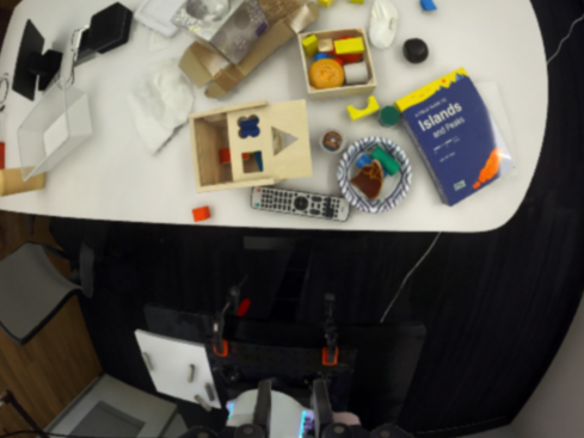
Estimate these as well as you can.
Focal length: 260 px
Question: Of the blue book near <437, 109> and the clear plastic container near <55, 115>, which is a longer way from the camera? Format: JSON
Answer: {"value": "clear plastic container"}

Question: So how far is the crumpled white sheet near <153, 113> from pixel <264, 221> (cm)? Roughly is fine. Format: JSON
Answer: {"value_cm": 38}

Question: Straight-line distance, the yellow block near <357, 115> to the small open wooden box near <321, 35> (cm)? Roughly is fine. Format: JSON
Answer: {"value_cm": 18}

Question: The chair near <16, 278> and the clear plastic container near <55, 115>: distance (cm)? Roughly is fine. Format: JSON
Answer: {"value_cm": 84}

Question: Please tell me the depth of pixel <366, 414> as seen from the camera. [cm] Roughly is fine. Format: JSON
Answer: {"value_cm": 49}

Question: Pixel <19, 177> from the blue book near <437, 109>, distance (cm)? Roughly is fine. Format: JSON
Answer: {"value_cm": 120}

